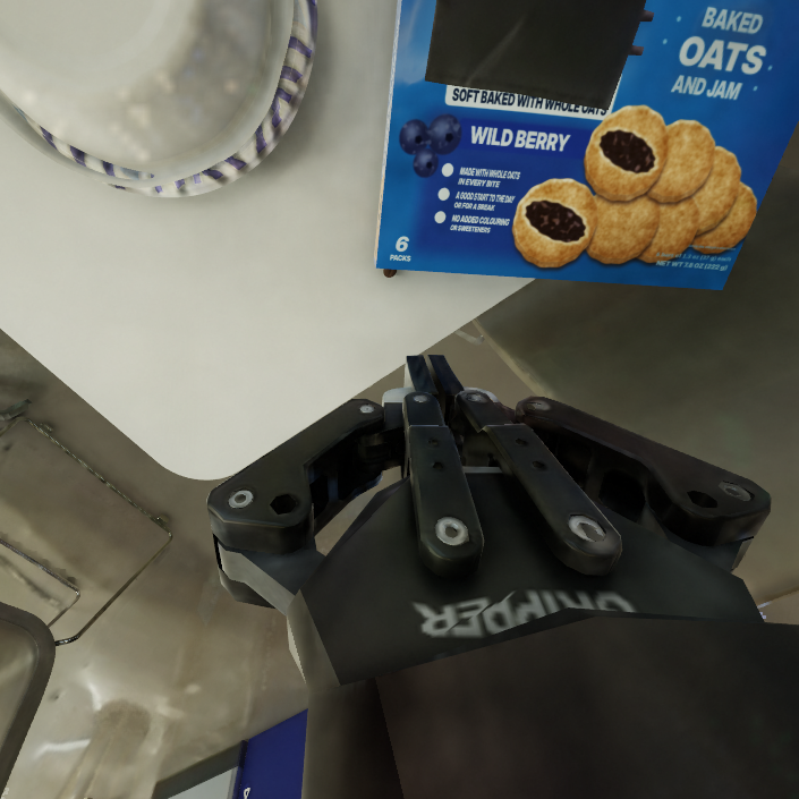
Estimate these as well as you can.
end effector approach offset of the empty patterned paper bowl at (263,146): 2.3in
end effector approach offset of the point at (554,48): 2.1in
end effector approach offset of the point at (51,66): 0.8in
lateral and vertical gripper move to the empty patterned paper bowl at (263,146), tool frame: 2.8in left, 3.8in up
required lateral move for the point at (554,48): right
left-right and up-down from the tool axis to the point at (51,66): 5.5in left, 4.6in up
